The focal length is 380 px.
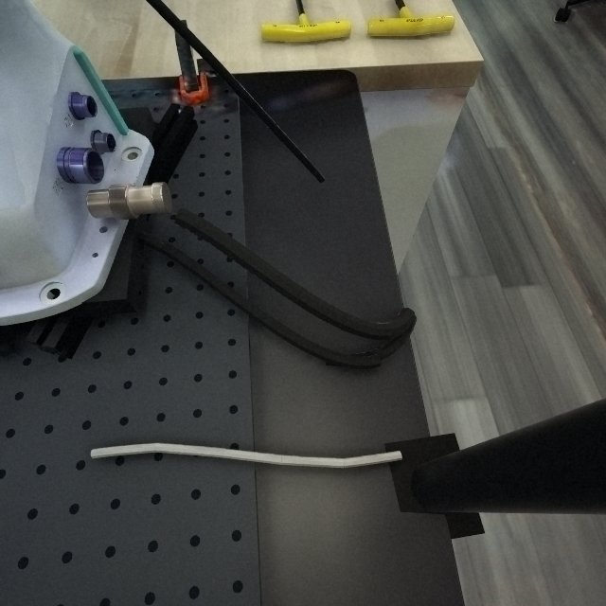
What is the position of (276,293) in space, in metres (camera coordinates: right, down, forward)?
(-0.023, -0.008, 0.325)

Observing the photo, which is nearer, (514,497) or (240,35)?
(514,497)

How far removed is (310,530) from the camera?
24.4 cm

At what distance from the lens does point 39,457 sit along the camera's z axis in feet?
0.830

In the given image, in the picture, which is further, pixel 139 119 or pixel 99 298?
pixel 139 119

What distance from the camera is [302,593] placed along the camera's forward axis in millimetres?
229

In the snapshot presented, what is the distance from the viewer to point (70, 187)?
261 mm

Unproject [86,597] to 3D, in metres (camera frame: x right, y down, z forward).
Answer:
(-0.123, 0.168, 0.219)

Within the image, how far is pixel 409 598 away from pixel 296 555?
0.231 ft

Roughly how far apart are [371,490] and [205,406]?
0.126 m

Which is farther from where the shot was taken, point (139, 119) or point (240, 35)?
point (240, 35)

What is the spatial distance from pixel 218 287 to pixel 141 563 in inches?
7.15

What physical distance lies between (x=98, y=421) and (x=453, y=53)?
628 millimetres

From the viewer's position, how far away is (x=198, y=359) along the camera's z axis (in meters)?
0.286

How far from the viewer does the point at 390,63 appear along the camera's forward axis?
0.533 meters

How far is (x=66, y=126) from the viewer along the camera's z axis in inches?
10.03

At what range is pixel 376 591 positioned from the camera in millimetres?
229
